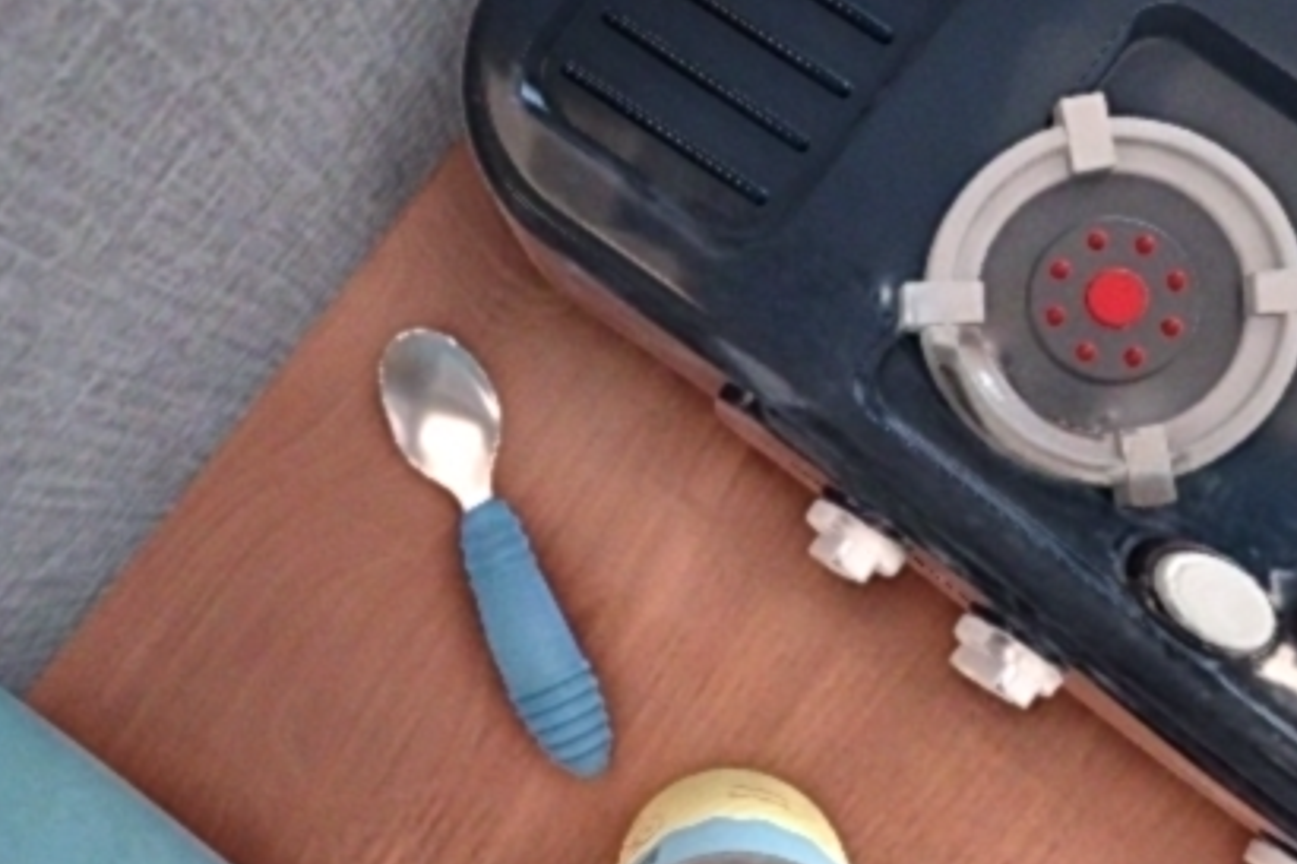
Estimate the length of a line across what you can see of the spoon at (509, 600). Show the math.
Physical size ≈ 13.1 cm
Opposite edges: (415, 329), (570, 772)
Size in pixels = √((570 − 415)² + (772 − 329)²) = 469 px
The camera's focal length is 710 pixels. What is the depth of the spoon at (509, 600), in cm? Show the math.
Depth = focal length × physical size / size in pixels = 710 × 13.1 / 469 = 19.8 cm
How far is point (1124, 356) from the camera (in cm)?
15.5
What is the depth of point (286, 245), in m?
0.196
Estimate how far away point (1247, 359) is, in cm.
15.5
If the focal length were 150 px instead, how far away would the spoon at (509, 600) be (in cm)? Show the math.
Depth = focal length × physical size / size in pixels = 150 × 13.1 / 469 = 4.2 cm
